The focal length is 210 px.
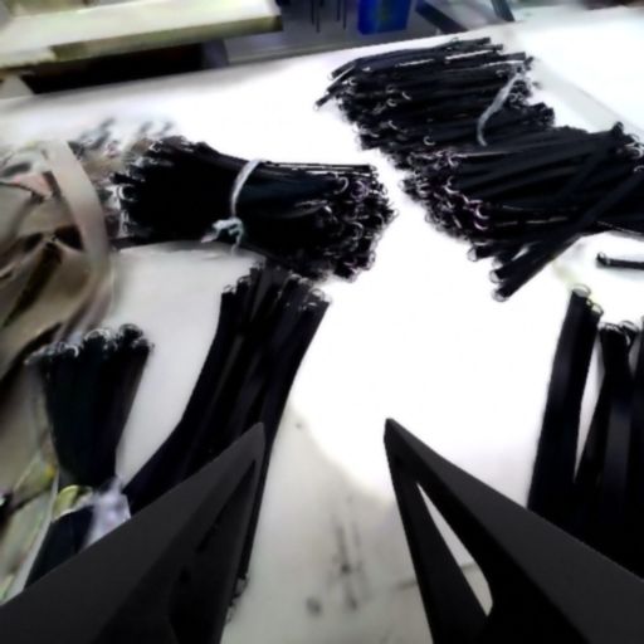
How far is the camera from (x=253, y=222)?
1.083ft

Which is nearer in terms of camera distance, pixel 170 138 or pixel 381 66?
pixel 170 138

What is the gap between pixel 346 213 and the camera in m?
0.30

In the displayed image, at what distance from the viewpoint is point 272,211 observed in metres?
0.31

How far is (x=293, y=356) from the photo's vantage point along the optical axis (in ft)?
0.95

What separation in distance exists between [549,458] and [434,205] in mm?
404

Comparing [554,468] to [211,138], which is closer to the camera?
[554,468]

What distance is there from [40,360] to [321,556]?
1.397ft

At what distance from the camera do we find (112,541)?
4.2 centimetres

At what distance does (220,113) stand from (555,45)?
3.505 ft

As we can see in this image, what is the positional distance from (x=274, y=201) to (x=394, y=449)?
0.33 meters

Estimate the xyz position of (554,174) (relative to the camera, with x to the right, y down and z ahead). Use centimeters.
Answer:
(38.2, -24.3, 35.2)

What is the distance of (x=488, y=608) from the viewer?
19.6cm

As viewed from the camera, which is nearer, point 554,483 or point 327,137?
point 554,483

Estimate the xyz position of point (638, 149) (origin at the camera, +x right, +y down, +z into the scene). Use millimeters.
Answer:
(531, -290, 359)

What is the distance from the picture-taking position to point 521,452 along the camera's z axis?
0.800ft

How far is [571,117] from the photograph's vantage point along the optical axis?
514mm
